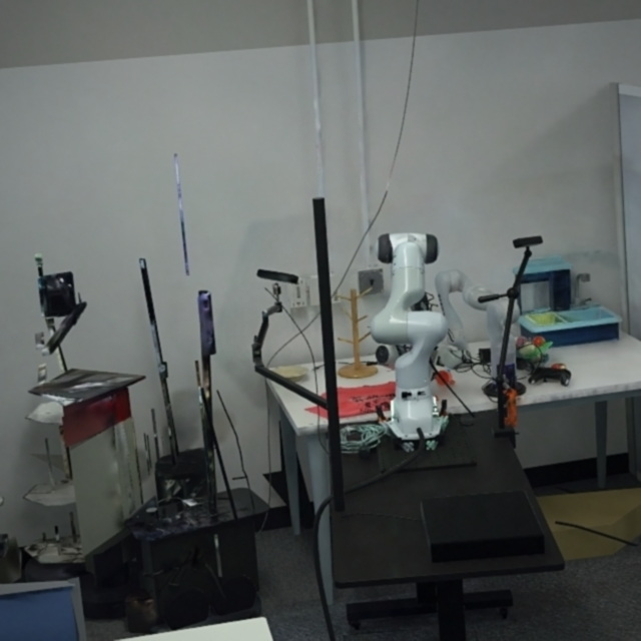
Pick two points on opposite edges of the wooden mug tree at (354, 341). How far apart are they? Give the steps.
Actual span ≈ 35.9 cm
Opposite edges: (352, 288), (357, 378)
Span in the image = sqrt((357 - 352)^2 + (378 - 288)^2) = 90 px
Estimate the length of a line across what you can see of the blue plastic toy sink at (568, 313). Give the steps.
Actual span ≈ 37.2 cm
Opposite edges: (563, 261), (572, 345)
Span in the image = sqrt((572 - 563)^2 + (345 - 261)^2) = 84 px
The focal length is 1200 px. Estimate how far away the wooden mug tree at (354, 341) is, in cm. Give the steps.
Depth = focal length * actual span / span in the image = 1200 * 35.9 / 90 = 478.7 cm
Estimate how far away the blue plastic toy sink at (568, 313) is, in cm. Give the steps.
Depth = focal length * actual span / span in the image = 1200 * 37.2 / 84 = 531.4 cm
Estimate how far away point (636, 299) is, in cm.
516.0
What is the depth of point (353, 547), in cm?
330.0
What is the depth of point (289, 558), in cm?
493.5
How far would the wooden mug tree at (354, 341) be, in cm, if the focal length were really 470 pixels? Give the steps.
Depth = focal length * actual span / span in the image = 470 * 35.9 / 90 = 187.5 cm
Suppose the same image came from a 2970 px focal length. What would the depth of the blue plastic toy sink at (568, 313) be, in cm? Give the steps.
Depth = focal length * actual span / span in the image = 2970 * 37.2 / 84 = 1315.3 cm
